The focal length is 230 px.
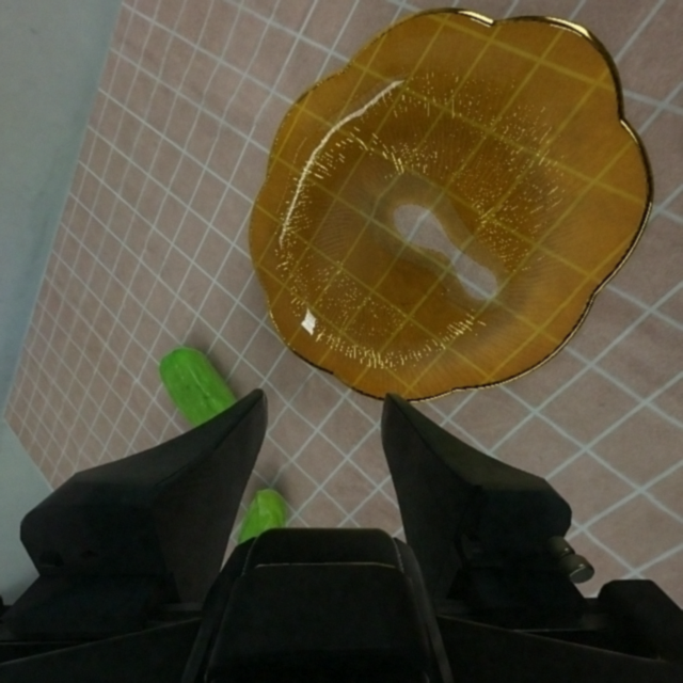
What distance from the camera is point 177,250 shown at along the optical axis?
27.3 centimetres

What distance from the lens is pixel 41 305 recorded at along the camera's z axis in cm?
37.7

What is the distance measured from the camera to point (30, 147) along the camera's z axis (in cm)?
29.1

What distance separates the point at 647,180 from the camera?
11.6cm

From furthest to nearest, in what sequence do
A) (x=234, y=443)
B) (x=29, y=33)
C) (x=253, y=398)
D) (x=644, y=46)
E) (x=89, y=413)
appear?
(x=89, y=413), (x=29, y=33), (x=644, y=46), (x=253, y=398), (x=234, y=443)

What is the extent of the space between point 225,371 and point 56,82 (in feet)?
1.337

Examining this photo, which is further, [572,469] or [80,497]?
[572,469]

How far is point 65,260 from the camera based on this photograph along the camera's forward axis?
1.135 feet

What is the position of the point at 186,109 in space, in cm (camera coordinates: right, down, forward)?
(-17.2, -25.7, 25.2)

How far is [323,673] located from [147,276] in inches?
15.16

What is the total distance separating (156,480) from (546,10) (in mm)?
324

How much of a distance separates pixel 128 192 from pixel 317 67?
0.271 meters

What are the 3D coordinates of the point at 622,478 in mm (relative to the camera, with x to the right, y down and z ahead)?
(197, 96, 160)

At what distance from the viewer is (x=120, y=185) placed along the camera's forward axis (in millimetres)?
296

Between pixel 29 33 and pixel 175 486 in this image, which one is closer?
pixel 175 486

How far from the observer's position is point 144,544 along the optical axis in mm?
44

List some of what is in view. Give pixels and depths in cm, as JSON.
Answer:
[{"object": "amber plate", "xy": [379, 138], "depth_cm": 18.6}, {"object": "green vegetable", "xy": [195, 388], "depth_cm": 23.2}]

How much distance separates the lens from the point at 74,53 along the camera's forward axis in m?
0.274
